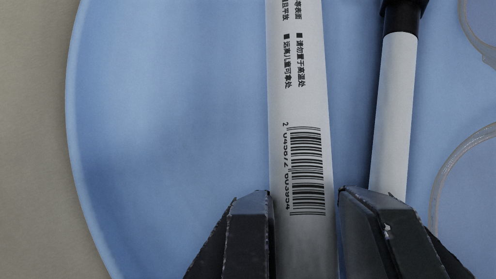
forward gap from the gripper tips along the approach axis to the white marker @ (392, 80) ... 1.4 in
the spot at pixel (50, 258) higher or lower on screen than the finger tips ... lower
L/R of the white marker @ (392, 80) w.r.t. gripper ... right
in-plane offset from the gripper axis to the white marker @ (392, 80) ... right 1.0 in; up 0.7 in
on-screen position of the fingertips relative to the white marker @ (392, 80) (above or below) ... below
